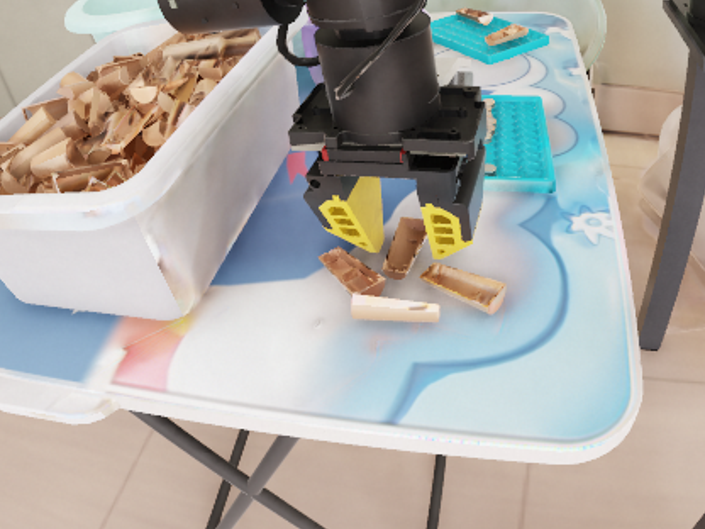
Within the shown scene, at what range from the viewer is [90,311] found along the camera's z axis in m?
0.38

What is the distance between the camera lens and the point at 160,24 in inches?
19.63

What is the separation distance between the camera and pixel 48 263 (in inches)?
13.42

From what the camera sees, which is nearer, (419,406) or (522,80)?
(419,406)

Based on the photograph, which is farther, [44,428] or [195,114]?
[44,428]

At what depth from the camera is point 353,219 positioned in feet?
1.12

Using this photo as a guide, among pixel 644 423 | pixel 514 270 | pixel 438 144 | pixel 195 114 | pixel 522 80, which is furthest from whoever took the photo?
pixel 644 423

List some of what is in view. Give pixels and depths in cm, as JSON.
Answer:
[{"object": "casing", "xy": [409, 309], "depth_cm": 32.2}]

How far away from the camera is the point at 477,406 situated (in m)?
0.28

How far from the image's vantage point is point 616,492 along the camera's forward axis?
29.71 inches

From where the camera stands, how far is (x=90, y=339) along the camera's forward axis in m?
0.36

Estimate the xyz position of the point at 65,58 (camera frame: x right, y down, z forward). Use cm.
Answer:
(-87.5, -65.4, 165.1)

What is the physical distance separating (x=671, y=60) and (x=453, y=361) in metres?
1.29

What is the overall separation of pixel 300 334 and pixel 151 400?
3.62 inches

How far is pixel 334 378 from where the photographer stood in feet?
1.02

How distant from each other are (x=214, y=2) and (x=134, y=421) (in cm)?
85.2

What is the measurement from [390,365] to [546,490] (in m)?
0.59

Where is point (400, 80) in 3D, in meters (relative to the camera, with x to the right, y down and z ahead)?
(0.023, -0.085, 0.270)
